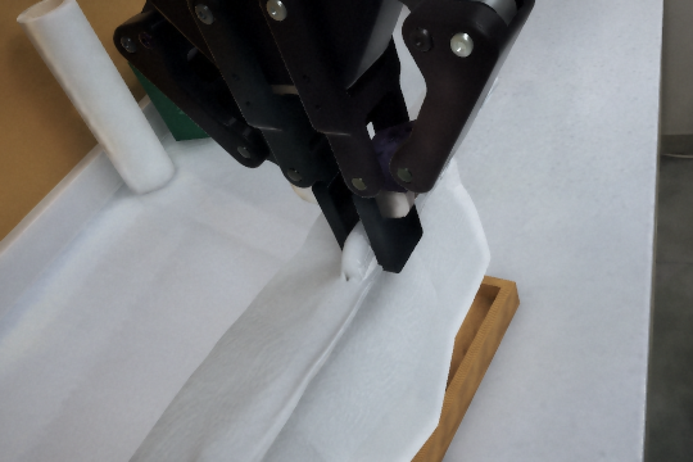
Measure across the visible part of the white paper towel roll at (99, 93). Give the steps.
True span ~ 5.7 cm
Edge pixels: (77, 109), (123, 78)
Span in pixels = sqrt((123 - 77)**2 + (109 - 78)**2) = 55 px
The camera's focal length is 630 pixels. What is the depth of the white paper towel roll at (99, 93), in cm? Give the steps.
Depth = focal length * true span / span in pixels = 630 * 5.7 / 55 = 65.3 cm
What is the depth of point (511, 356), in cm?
45.1
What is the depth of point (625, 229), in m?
0.511
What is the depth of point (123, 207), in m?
0.732
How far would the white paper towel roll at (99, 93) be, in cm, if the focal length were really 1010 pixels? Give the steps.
Depth = focal length * true span / span in pixels = 1010 * 5.7 / 55 = 104.7 cm
